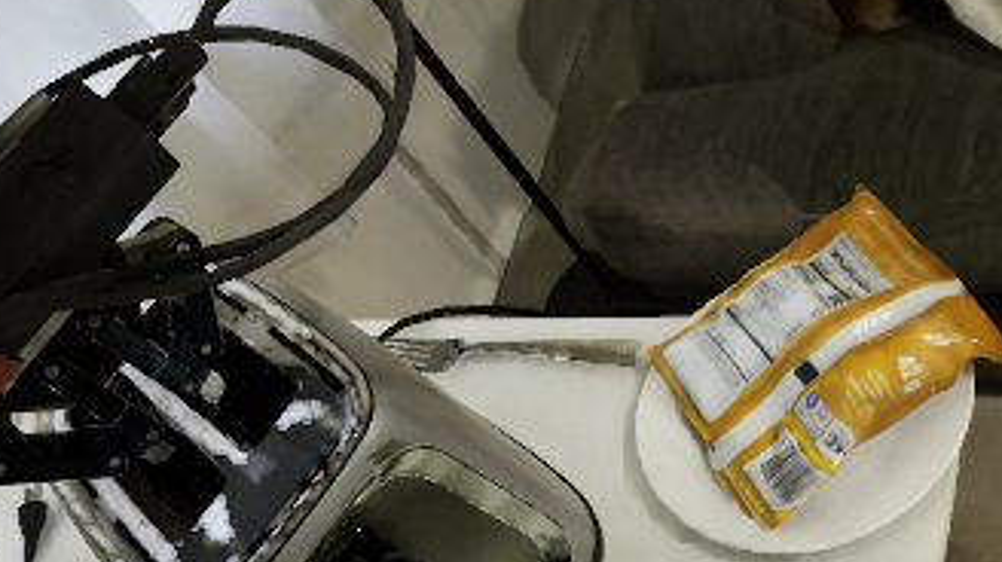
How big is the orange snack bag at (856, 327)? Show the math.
Actual size ≈ 14.6 cm
Opposite edges: (705, 437), (943, 265)
Size in pixels = sqrt((943 - 705)^2 + (437 - 265)^2) = 294 px
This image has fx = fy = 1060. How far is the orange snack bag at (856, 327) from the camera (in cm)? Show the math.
Distance = focal length * actual size / size in pixels = 1060 * 14.6 / 294 = 52.6 cm
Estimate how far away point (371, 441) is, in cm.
41.2
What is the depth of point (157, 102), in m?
0.313
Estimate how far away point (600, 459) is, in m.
0.621
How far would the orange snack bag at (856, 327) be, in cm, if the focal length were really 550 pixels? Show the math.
Distance = focal length * actual size / size in pixels = 550 * 14.6 / 294 = 27.3 cm
